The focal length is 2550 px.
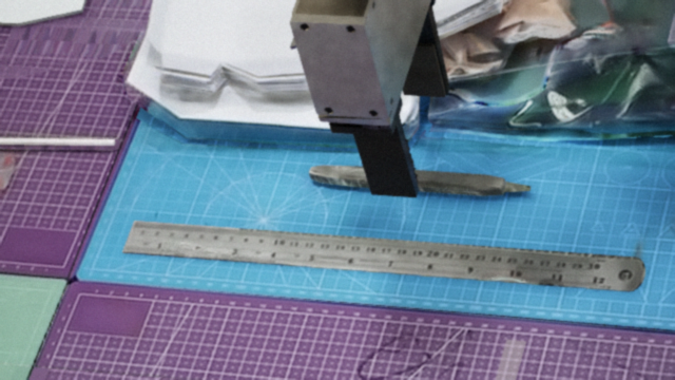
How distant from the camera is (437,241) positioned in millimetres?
1570

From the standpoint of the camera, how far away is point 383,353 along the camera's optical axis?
151.9 centimetres

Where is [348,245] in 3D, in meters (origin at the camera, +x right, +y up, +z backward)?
(0.007, -0.034, -1.578)

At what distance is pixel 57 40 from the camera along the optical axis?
5.753 ft

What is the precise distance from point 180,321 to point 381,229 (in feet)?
0.449

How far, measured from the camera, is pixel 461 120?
1.623 metres

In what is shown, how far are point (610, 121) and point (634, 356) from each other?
0.173m

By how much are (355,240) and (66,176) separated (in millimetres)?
210

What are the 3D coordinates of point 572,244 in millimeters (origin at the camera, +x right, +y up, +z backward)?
(142, -33, -1549)

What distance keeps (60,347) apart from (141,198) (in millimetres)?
124

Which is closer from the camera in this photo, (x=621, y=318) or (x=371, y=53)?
(x=371, y=53)

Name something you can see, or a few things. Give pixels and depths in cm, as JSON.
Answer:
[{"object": "grey utility knife", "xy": [444, 183], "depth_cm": 158.9}, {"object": "white strip", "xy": [39, 143], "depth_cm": 168.6}, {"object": "steel ruler", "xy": [286, 251], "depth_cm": 158.4}]

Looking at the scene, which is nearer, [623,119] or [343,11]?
[343,11]

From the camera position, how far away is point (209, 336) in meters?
1.552

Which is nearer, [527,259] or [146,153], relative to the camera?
[527,259]

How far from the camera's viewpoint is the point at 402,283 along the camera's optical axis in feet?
5.092

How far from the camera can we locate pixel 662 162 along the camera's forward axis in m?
1.580

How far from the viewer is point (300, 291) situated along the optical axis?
5.126ft
